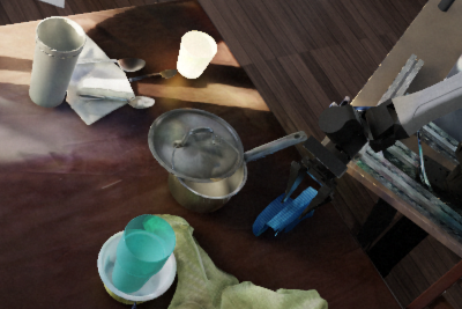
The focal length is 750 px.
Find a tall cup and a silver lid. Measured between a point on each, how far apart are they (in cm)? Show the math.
Tall cup: at (57, 60), depth ≈ 138.6 cm
Silver lid: at (192, 152), depth ≈ 146.7 cm
Offset across the image ≈ 29.5 cm
Depth offset = 146.7 − 138.6 = 8.1 cm
Distance = √(offset across the image² + depth offset²) = √(29.5² + 8.1²) = 30.6 cm
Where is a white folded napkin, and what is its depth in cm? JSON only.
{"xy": [88, 82], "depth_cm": 157.5}
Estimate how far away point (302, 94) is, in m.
2.908
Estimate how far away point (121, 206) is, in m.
1.427
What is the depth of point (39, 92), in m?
1.460
